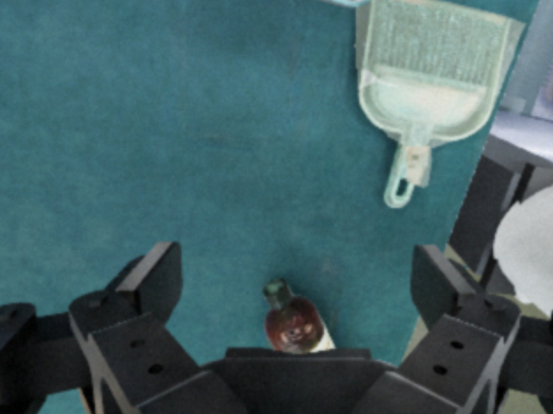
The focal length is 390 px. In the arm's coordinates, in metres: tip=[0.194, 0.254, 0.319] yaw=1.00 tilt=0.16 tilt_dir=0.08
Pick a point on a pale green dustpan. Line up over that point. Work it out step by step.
Pale green dustpan: pixel (421, 64)
Going straight down, the gripper lands at: (272, 116)
Offset right in the picture ≈ 0.140 m
Offset up in the picture ≈ 0.056 m
Picture right, in the arm's axes = (cos(yaw), sin(yaw)) = (cos(1.00), sin(1.00)) = (0.540, 0.841)
Picture up, in the arm's axes = (-sin(yaw), cos(yaw)) = (-0.841, 0.540)
Move = offset right * picture right + offset up * picture up = 0.140 * (0.540, 0.841) + 0.056 * (-0.841, 0.540) = (0.029, 0.148) m
Target = tip + move = (0.194, 0.254) + (0.029, 0.148) = (0.223, 0.402) m
Length of the move = sqrt(0.029^2 + 0.148^2) = 0.151 m
Lined up before moving (within 0.02 m)? 0.151 >= 0.02, so no
